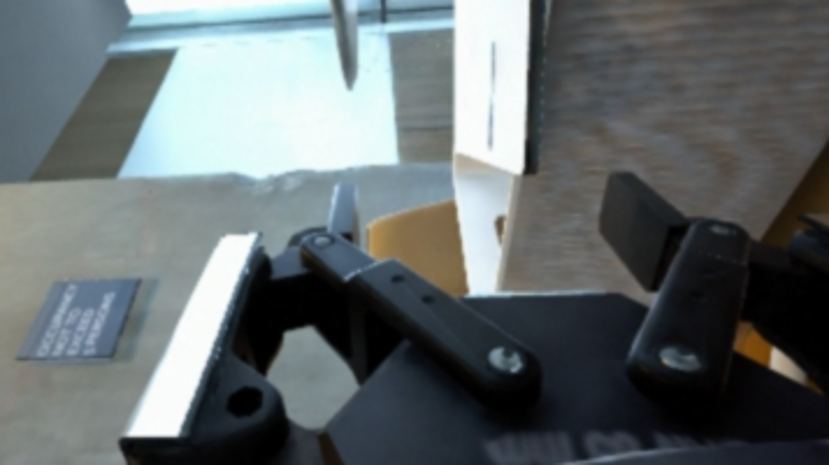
How far ahead along the tool axis is the white lid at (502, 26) from the TCP?
A: 8.7in
B: 4.2in
=> B
How far ahead along the tool axis is the spot at (656, 24) from the TCP?
A: 2.7in
B: 5.7in
=> A
How far ahead along the tool axis is the spot at (447, 284) from the TCP?
A: 24.5in
B: 11.9in
C: 50.4in
D: 5.8in
=> B
